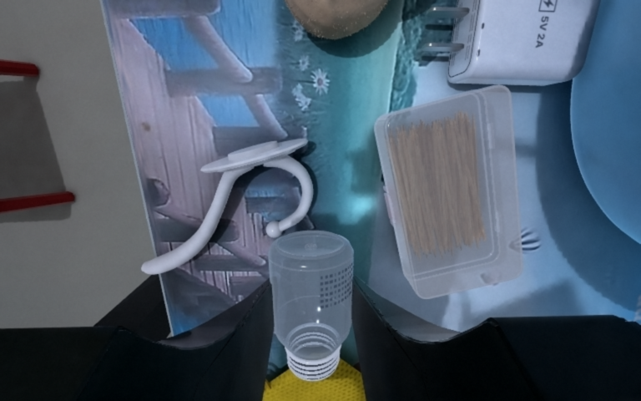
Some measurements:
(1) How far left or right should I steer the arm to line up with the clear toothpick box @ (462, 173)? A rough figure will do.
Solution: Right by 7 centimeters.
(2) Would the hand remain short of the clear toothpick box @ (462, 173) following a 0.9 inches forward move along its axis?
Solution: No.
